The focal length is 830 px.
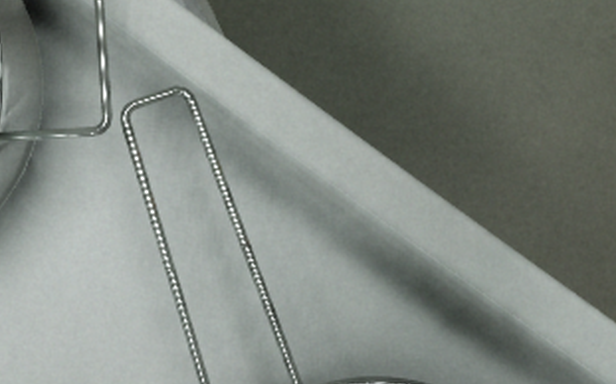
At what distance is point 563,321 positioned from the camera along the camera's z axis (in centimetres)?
17.0

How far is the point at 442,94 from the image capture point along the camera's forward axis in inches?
36.23

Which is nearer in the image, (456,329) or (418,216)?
(418,216)

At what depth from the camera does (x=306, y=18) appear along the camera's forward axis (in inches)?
36.32

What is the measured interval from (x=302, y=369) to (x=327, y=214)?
38mm

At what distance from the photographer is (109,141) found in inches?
7.94

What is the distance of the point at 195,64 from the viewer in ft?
0.56

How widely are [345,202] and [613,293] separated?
2.712ft

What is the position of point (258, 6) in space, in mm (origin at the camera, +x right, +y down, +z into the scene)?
(-55, -207, 925)

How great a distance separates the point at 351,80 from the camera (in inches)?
36.41

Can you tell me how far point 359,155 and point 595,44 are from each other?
2.673 ft

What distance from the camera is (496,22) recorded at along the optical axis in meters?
0.91

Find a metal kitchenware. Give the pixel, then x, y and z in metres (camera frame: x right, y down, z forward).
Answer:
(199,363), at (-0.022, 0.035, 0.174)

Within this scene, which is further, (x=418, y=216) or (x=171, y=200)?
(x=171, y=200)

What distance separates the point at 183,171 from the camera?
0.660ft

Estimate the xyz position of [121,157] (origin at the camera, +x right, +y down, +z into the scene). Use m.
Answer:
(-0.044, -0.008, 0.202)

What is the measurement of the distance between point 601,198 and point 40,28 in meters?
0.82

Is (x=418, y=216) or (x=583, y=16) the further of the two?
(x=583, y=16)
